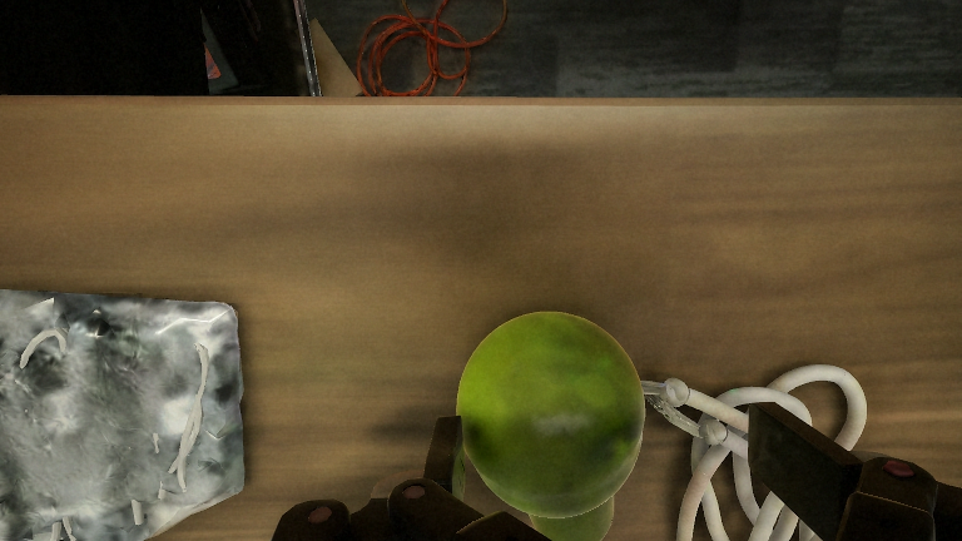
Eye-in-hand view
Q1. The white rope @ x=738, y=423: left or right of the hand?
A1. right

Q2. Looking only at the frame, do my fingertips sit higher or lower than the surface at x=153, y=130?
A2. lower

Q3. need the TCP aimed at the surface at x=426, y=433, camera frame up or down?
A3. down

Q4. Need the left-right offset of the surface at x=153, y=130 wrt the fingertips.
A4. 0.146 meters left

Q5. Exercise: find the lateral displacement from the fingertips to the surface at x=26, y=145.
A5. 0.188 meters left

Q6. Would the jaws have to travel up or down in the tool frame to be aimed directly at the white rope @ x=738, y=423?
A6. down

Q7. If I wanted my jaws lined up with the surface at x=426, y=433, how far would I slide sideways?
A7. 0.060 meters left

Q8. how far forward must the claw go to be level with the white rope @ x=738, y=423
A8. approx. 0.023 meters

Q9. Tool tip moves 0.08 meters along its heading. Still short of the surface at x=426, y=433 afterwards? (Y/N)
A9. N

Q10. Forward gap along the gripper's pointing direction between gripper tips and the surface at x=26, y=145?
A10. approx. 0.016 meters

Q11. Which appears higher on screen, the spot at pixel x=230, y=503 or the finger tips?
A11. the finger tips

